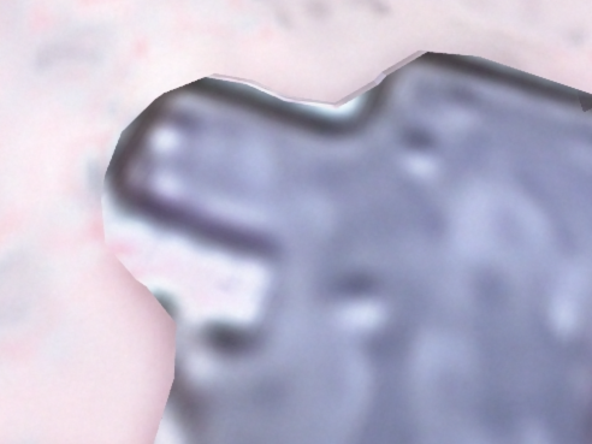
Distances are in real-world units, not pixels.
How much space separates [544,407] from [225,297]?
0.05 metres

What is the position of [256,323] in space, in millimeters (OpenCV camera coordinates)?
(-6, 15, 93)

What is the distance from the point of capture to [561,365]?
0.09m

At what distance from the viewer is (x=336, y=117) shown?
0.11 metres

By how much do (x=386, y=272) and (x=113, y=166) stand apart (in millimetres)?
48

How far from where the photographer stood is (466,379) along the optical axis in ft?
0.28

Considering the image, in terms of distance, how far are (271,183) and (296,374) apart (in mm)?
31

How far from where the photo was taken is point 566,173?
0.318ft

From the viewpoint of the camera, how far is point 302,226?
9.8 centimetres

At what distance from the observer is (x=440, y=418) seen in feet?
0.28

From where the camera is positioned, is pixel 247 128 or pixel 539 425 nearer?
pixel 539 425

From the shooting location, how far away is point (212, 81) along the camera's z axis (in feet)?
0.36

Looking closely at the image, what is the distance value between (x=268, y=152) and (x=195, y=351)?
3.4 cm

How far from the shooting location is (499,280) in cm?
9.1

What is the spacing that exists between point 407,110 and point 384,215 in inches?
0.79

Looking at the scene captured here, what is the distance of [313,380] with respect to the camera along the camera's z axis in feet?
0.29

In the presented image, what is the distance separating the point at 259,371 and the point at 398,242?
0.03m

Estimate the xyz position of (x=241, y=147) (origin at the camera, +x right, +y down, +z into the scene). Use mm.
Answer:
(-9, -12, 105)

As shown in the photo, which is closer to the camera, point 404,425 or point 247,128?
point 404,425

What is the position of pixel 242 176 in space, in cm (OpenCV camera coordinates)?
(-0.9, -0.7, 10.2)

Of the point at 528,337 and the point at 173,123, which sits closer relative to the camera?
the point at 528,337
